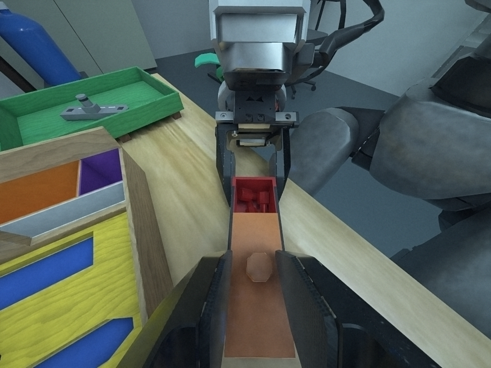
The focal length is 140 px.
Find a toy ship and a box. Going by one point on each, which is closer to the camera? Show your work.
Toy ship: pixel (74, 114), depth ≈ 19.2 cm
Box: pixel (108, 184), depth ≈ 14.7 cm
Comparison: 14.7 < 19.2
Answer: box
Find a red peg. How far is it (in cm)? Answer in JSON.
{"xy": [244, 192], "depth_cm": 12.8}
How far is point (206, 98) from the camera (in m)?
1.620
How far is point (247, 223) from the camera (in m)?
0.101
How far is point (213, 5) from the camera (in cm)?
6.7
